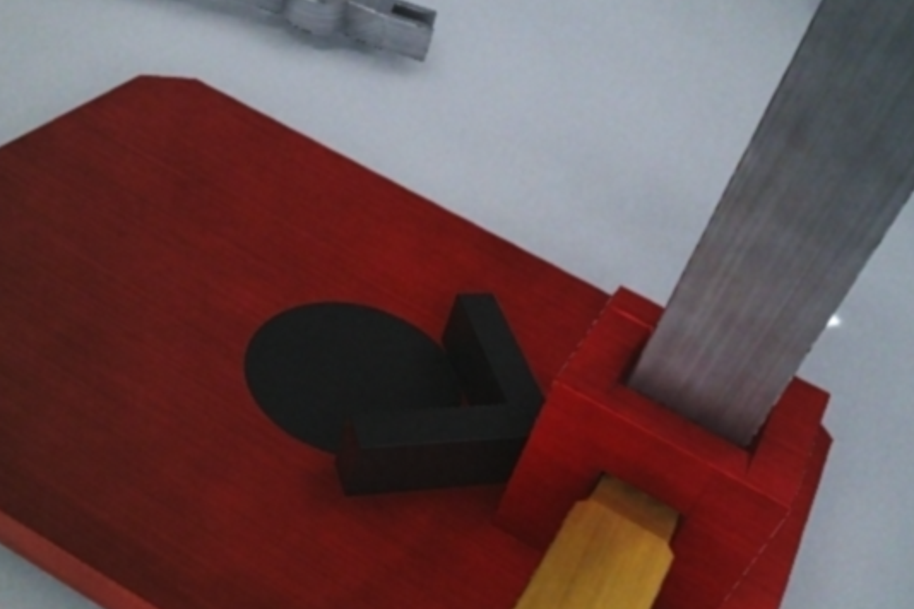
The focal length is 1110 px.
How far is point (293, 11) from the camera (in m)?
0.304
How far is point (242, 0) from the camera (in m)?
0.308
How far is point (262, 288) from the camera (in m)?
0.212
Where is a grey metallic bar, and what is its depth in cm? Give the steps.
Position in the image: (793, 272)
Endpoints: (749, 142), (895, 218)
Size in pixels = √((895 - 749)² + (218 - 142)²) = 165 px
Physical size ≈ 2.0 cm
Distance from the camera = focal length × physical size / size in pixels = 1110 × 2.0 / 165 = 13.5 cm
